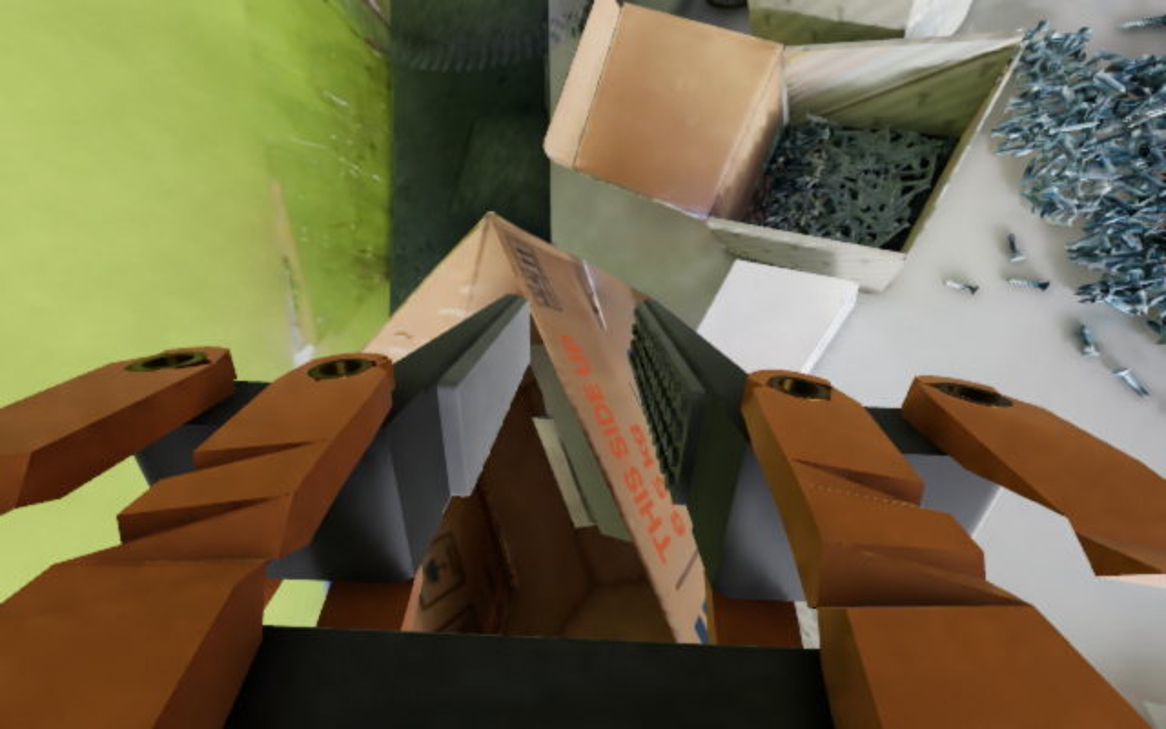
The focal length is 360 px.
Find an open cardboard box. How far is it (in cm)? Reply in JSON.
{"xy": [678, 152], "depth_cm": 27.2}
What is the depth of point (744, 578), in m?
0.04
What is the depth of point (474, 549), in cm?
31.2
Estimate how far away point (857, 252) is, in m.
0.23
